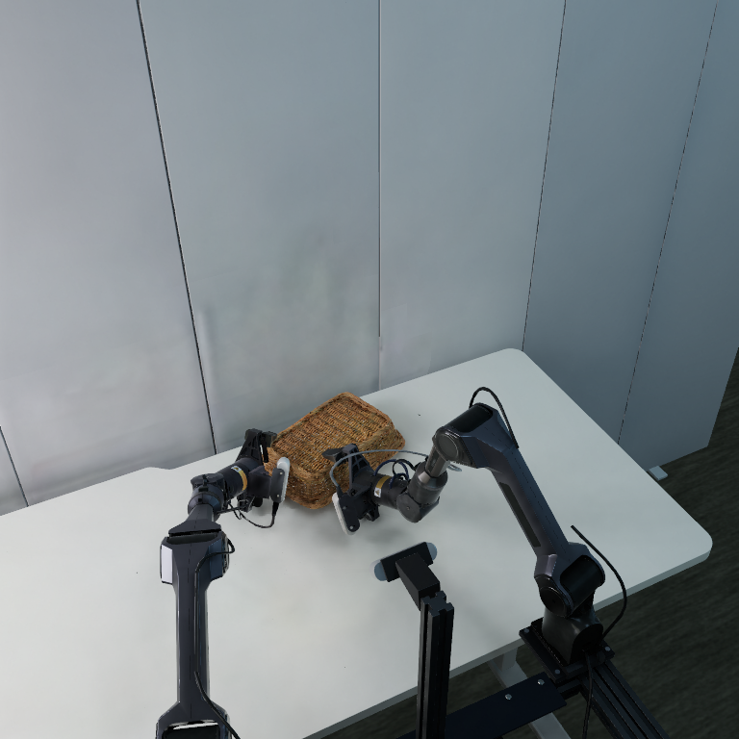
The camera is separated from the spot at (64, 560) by 1.74m.
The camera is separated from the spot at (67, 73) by 1.42m.
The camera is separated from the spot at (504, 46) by 1.76m.
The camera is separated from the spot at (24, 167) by 1.48m.
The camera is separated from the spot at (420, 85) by 1.72m.
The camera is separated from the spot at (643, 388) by 2.66m.
